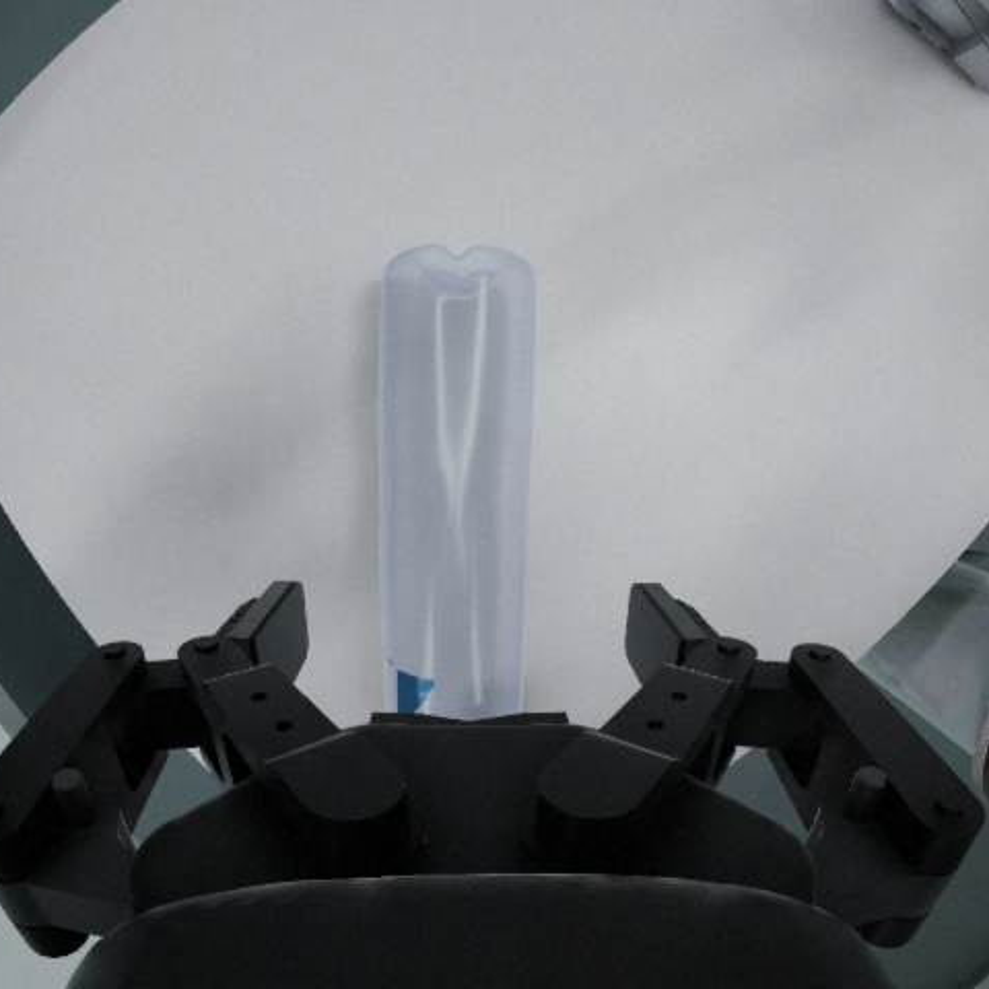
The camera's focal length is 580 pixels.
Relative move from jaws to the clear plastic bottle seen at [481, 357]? 6mm right; 68mm up; 61mm forward.
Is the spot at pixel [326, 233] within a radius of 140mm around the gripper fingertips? Nope.
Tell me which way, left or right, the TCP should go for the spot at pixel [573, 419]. Right.
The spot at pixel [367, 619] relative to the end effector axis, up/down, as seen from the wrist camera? 55mm down.
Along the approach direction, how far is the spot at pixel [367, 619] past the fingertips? Roughly 116mm.
